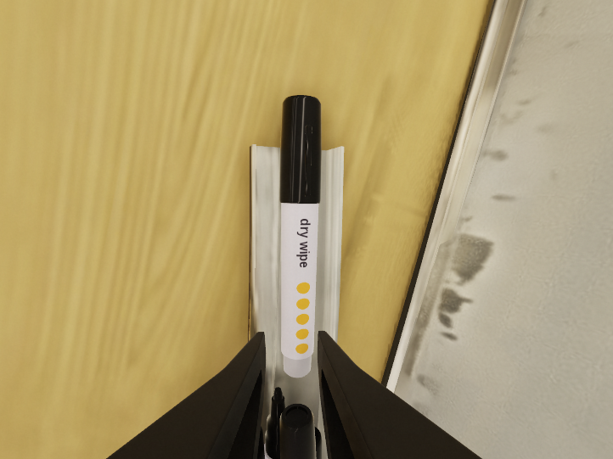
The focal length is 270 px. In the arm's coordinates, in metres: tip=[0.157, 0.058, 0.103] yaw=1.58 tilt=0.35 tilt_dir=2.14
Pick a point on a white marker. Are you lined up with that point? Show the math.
White marker: at (301, 239)
Where the gripper would land: (274, 313)
Offset right in the image ≈ 0.009 m
Offset up in the image ≈ 0.042 m
Image right, in the arm's axes = (cos(yaw), sin(yaw)) = (cos(1.58), sin(1.58)) = (-0.009, 1.000)
Image up, in the arm's axes = (-sin(yaw), cos(yaw)) = (-1.000, -0.009)
Move = offset right * image right + offset up * image up = 0.009 * (-0.009, 1.000) + 0.042 * (-1.000, -0.009) = (-0.042, 0.009) m
Goal = tip + move = (0.157, 0.058) + (-0.042, 0.009) = (0.115, 0.067) m
Length of the move = sqrt((-0.042)^2 + 0.009^2) = 0.043 m
Lined up (within 0.02 m)? 0.043 >= 0.02, so no
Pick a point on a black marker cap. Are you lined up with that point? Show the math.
Black marker cap: at (306, 124)
Where the gripper would land: (274, 313)
Offset right in the image ≈ 0.011 m
Offset up in the image ≈ 0.087 m
Image right, in the arm's axes = (cos(yaw), sin(yaw)) = (cos(1.58), sin(1.58)) = (-0.009, 1.000)
Image up, in the arm's axes = (-sin(yaw), cos(yaw)) = (-1.000, -0.009)
Move = offset right * image right + offset up * image up = 0.011 * (-0.009, 1.000) + 0.087 * (-1.000, -0.009) = (-0.087, 0.010) m
Goal = tip + move = (0.157, 0.058) + (-0.087, 0.010) = (0.070, 0.068) m
Length of the move = sqrt((-0.087)^2 + 0.010^2) = 0.088 m
Lined up (within 0.02 m)? 0.088 >= 0.02, so no
